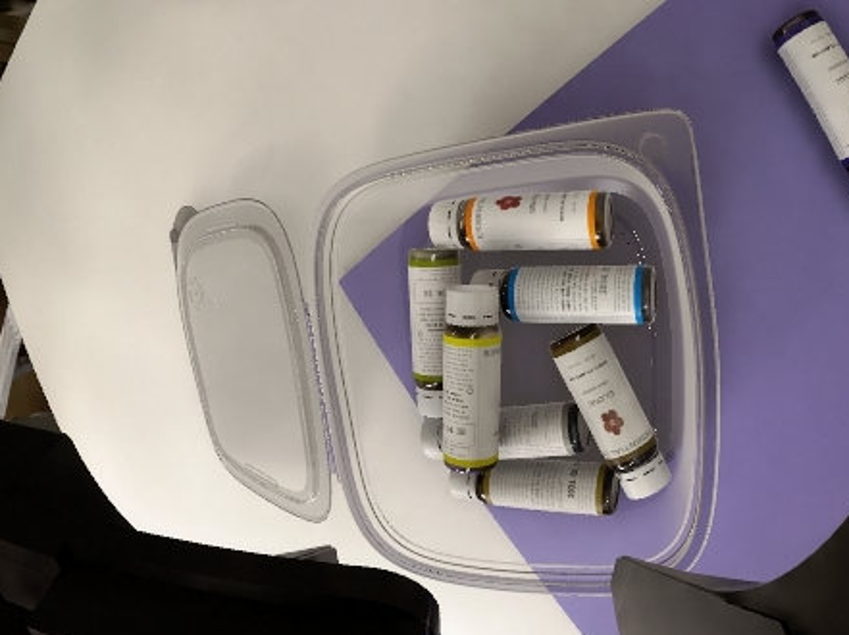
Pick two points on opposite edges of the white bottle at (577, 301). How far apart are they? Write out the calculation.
Actual size ≈ 2.3 cm
Endpoints: (577, 265), (577, 322)
Apparent size = 322 - 265 = 57 px
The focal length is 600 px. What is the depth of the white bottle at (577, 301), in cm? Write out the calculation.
Distance = focal length × actual size / apparent size = 600 × 2.3 / 57 = 24.2 cm
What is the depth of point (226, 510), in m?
0.387
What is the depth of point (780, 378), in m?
0.226
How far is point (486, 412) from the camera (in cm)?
24.0
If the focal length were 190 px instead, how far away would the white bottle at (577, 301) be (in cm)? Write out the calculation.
Distance = focal length × actual size / apparent size = 190 × 2.3 / 57 = 7.7 cm
